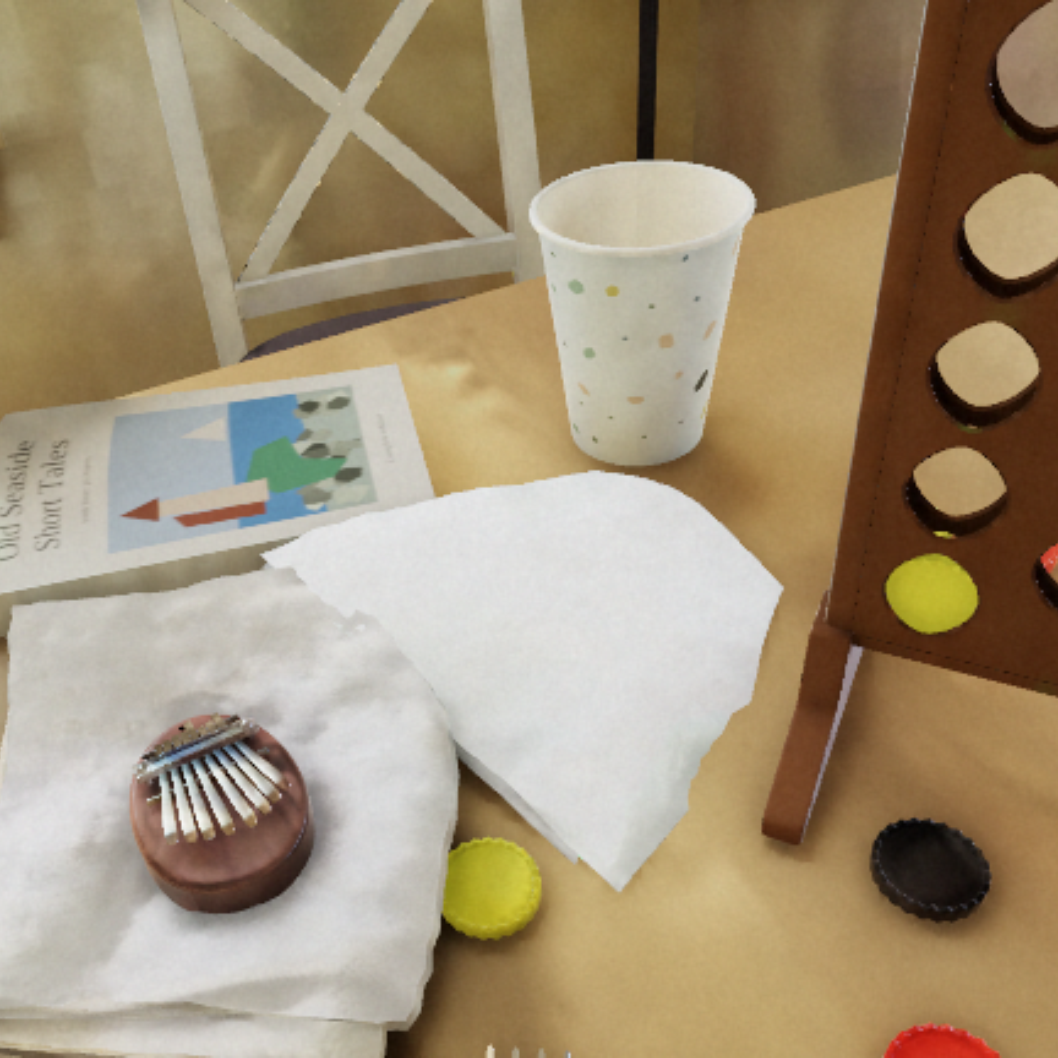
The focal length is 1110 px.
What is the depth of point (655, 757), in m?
0.37
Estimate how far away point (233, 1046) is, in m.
0.30
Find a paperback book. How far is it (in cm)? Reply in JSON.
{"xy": [211, 468], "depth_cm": 48.3}
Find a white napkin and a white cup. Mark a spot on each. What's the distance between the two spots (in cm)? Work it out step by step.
White napkin: pixel (586, 633), depth ~ 39.8 cm
White cup: pixel (655, 297), depth ~ 43.5 cm
Difference in the image plane ~ 13.2 cm
Depth difference = 43.5 - 39.8 = 3.7 cm
Straight-line distance = sqrt(difference in the image plane**2 + depth difference**2) = sqrt(13.2**2 + 3.7**2) = 13.7 cm
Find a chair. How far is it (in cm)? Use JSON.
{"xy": [248, 290], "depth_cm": 115.7}
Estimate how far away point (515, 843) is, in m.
0.35
